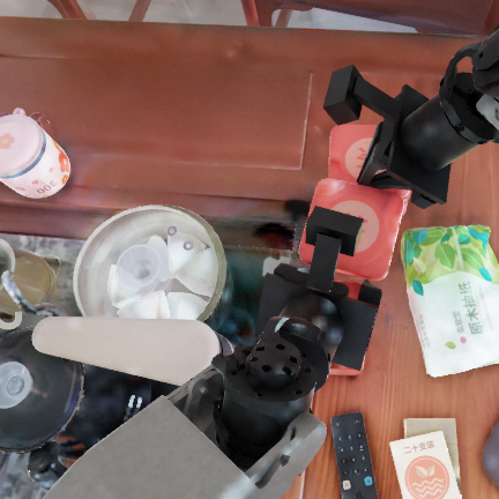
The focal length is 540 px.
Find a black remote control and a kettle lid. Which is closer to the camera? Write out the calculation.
Black remote control: at (362, 475), depth ≈ 56.1 cm
Kettle lid: at (46, 389), depth ≈ 50.5 cm
Compare the depths: 50.5 < 56.1
Answer: kettle lid
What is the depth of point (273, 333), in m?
0.375
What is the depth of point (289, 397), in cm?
33.8
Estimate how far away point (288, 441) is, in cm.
33.0
